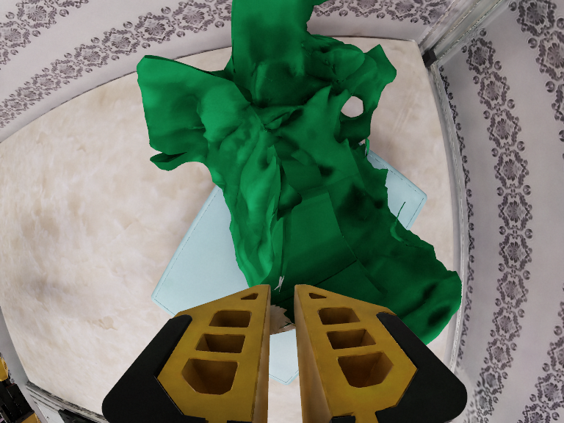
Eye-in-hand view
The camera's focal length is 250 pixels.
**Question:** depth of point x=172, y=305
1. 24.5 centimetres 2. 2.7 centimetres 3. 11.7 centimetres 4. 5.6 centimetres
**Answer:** 1

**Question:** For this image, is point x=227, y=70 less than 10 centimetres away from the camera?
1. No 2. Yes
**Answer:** 1

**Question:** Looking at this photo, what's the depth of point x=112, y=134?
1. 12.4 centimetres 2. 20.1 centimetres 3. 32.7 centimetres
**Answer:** 3

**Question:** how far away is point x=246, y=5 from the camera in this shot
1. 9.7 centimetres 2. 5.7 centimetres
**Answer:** 1

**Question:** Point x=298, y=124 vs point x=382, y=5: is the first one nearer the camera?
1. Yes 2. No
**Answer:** 1

